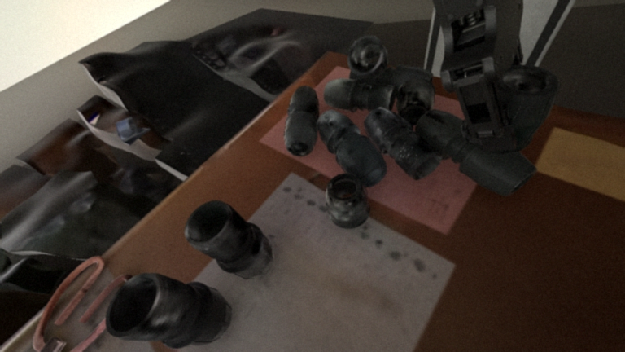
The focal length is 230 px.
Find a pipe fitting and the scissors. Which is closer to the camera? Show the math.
Pipe fitting: at (241, 247), depth ≈ 18.5 cm
Scissors: at (51, 347), depth ≈ 23.5 cm
Comparison: 18.5 < 23.5
Closer to the camera: pipe fitting
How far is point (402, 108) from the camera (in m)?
0.290
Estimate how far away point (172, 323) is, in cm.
15.6
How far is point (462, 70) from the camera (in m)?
0.134
